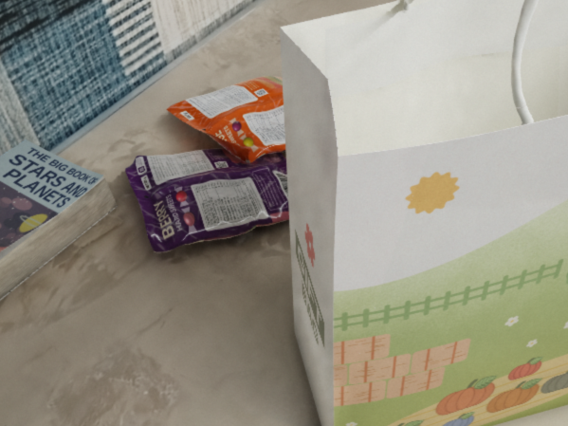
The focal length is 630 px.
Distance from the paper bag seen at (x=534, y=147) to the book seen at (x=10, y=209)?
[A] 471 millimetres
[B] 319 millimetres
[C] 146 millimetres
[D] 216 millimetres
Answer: [A]
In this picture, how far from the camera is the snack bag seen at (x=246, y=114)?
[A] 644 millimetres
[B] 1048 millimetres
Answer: [A]
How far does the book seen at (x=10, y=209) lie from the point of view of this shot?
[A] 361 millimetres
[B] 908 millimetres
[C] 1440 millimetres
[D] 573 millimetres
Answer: [D]
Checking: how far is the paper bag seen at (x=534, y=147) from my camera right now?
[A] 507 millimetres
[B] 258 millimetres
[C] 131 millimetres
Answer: [B]
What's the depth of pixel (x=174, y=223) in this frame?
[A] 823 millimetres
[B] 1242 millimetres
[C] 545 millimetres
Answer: [C]
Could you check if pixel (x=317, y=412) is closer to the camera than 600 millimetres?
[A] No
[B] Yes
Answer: [B]
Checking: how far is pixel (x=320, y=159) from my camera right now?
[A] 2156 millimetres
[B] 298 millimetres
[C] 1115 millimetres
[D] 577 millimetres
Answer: [B]
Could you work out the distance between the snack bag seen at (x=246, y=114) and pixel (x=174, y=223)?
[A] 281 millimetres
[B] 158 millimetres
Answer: [B]
